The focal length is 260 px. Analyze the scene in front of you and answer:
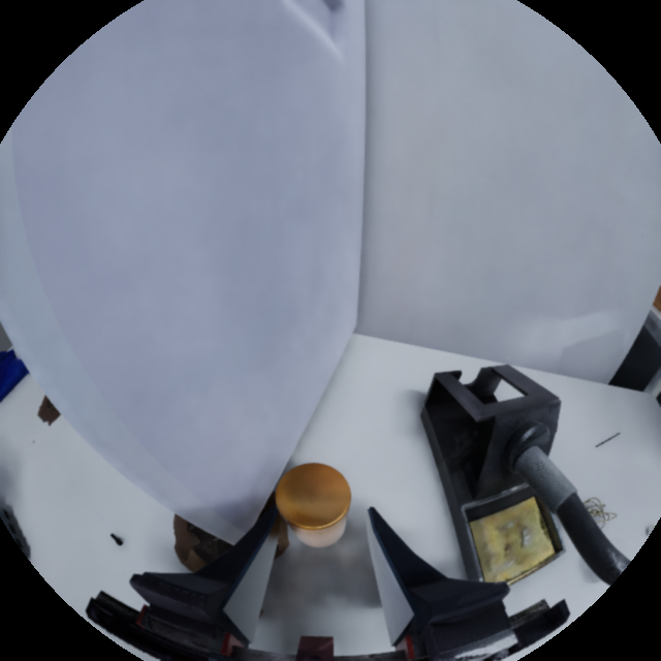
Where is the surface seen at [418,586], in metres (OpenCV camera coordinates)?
(0.029, 0.084, 0.053)

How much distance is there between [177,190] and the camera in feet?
0.151

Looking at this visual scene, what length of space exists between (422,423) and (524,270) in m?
0.171

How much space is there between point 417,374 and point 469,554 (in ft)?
0.568

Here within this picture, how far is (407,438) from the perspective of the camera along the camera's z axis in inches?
7.42

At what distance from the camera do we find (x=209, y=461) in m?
0.076

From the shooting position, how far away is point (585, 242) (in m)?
0.152

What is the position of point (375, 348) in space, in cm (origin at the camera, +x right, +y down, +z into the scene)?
(4.9, 2.0, 28.1)

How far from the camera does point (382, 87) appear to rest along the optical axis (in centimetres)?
15.0

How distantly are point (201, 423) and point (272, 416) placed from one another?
5.3 centimetres

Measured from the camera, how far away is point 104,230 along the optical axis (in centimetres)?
3.3

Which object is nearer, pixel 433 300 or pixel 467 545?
pixel 467 545

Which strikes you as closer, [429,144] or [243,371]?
[243,371]

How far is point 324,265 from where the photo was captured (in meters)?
0.150

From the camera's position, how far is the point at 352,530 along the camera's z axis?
131 mm

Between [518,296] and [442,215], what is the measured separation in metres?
0.111

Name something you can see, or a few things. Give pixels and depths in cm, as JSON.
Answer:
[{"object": "black soldering iron stand", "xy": [527, 534], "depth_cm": 9.8}, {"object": "copper coloured cylinder", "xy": [315, 539], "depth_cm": 10.1}]

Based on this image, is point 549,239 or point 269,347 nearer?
point 269,347
